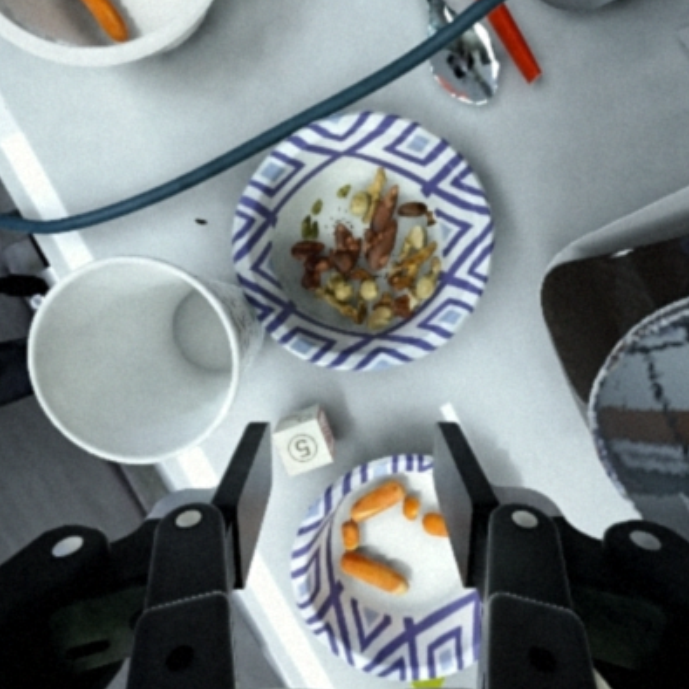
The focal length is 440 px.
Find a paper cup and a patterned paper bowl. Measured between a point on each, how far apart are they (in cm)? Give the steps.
Paper cup: pixel (164, 351), depth ≈ 27.4 cm
Patterned paper bowl: pixel (342, 164), depth ≈ 27.5 cm
Gap across the image ≈ 16.2 cm
Depth gap = 27.5 − 27.4 = 0.1 cm
Straight-line distance = √(gap across the image² + depth gap²) = √(16.2² + 0.1²) = 16.2 cm
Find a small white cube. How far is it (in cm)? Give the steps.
Position in the image: (309, 431)
Edge pixels: (294, 413), (315, 469)
Size in pixels = √((315 − 294)² + (469 − 413)²) = 60 px
True size ≈ 3.9 cm
Depth = focal length × true size / size in pixels = 440 × 3.9 / 60 = 28.6 cm
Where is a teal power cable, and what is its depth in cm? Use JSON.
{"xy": [414, 58], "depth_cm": 22.9}
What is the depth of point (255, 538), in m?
0.10
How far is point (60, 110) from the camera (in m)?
0.28
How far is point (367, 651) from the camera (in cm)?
28.5
